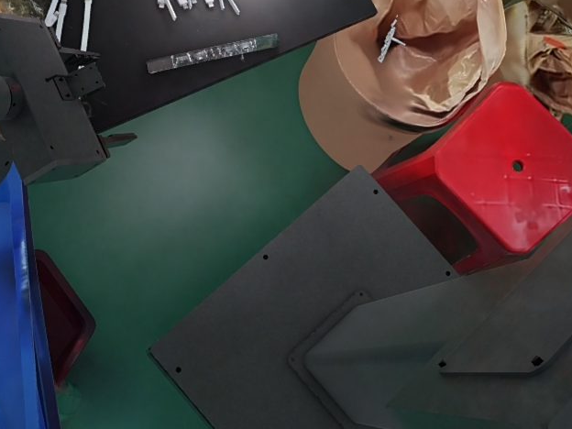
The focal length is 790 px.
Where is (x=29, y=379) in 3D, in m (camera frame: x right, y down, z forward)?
(-0.327, 0.209, 1.021)

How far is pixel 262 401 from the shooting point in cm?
137.5

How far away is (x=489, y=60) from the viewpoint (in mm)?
1555

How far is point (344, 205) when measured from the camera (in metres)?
1.472

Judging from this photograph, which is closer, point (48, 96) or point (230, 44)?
point (48, 96)

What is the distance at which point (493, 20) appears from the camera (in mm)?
1545

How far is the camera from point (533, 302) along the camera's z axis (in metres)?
0.652

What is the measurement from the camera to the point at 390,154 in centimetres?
178.9

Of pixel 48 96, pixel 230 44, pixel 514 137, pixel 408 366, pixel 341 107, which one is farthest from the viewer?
pixel 341 107

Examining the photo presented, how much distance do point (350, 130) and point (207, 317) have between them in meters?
0.574

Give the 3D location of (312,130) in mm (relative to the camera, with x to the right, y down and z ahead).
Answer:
(63, -203, 1914)

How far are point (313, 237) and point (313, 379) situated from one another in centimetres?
24.9

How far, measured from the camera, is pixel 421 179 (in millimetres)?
1533

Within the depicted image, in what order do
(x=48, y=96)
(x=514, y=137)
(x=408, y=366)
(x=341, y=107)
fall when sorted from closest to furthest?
(x=48, y=96), (x=408, y=366), (x=514, y=137), (x=341, y=107)

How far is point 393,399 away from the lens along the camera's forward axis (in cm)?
73.4

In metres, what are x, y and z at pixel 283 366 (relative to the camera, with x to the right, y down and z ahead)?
(-0.004, 0.262, 1.394)

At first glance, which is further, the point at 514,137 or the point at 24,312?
the point at 514,137

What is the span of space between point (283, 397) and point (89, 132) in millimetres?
731

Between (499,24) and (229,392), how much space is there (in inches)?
34.11

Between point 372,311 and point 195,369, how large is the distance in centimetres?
32.7

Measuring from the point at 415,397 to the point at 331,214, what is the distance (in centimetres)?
79.0

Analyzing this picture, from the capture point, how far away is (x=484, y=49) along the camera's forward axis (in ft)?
5.115
